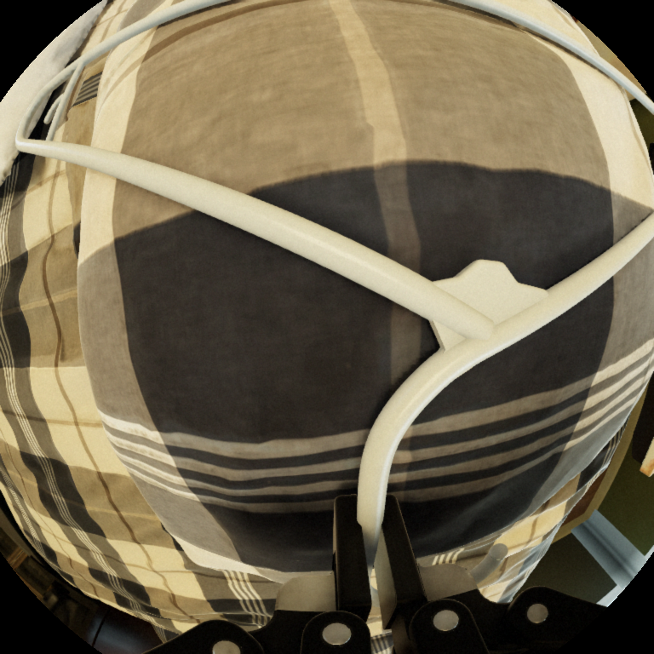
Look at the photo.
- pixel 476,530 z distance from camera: 9 cm
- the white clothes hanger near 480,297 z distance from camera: 5 cm
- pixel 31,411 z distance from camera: 20 cm
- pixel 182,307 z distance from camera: 6 cm
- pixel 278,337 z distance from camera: 6 cm
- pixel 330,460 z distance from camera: 7 cm
